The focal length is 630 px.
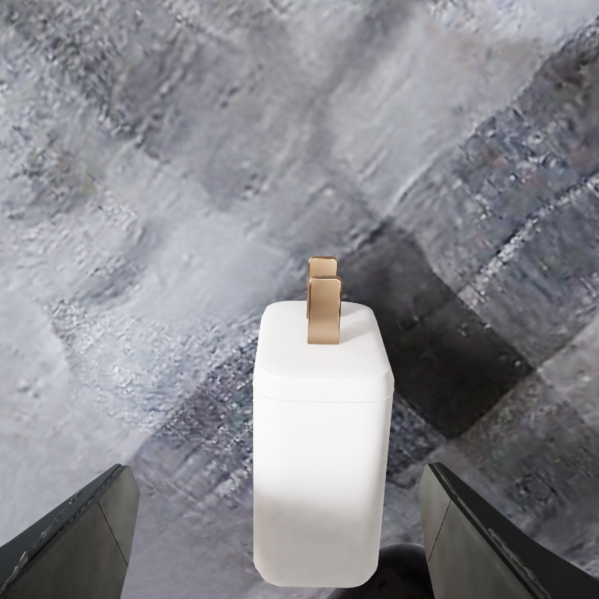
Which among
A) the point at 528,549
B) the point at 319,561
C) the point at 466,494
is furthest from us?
the point at 319,561

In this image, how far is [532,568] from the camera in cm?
7.6

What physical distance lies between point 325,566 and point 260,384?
0.04m

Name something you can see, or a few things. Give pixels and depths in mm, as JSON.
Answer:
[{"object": "white charger block", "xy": [319, 496], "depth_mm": 119}]

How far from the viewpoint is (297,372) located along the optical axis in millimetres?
112

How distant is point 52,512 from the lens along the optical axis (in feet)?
0.31

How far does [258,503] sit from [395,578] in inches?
1.92

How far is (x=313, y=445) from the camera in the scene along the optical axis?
11.5 centimetres

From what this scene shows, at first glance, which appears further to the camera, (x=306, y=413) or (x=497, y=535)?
(x=306, y=413)

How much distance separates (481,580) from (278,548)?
0.157 ft

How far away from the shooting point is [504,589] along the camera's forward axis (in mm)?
78

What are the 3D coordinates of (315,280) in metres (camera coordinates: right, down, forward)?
(0.003, -0.003, 0.117)

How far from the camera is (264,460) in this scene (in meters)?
0.12

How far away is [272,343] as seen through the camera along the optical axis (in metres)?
0.12

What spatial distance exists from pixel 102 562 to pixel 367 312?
0.07m

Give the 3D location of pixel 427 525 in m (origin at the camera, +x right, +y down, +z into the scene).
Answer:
(0.024, 0.043, 0.118)

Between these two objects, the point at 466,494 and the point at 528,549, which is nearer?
the point at 528,549

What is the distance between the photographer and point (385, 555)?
15.6 centimetres
